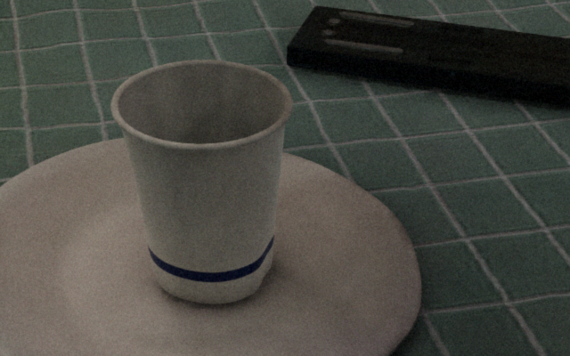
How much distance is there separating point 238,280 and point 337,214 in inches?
3.20

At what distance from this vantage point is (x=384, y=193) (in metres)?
0.548

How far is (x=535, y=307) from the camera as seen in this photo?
475 mm

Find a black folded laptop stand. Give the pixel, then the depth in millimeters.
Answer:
(544, 61), 637 millimeters

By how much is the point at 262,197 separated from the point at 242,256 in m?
0.027

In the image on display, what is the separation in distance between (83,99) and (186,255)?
198 millimetres

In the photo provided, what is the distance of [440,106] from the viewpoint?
0.622 meters

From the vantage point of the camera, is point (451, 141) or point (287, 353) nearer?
point (287, 353)

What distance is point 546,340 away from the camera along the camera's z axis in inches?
17.99

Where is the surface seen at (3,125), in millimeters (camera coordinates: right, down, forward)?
(-148, -28, 590)

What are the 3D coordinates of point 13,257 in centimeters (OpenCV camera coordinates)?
(-11.6, 3.4, 48.1)

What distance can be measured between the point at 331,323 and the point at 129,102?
12.1 cm

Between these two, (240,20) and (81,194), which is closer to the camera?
(81,194)

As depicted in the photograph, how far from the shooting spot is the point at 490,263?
50.1cm

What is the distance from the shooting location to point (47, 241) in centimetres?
49.8

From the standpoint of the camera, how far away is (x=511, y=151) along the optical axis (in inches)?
22.96

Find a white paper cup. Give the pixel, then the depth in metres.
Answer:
(204,182), 0.426 metres

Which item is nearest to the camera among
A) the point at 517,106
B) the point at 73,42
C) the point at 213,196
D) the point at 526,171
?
the point at 213,196

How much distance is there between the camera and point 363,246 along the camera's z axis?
0.503 metres
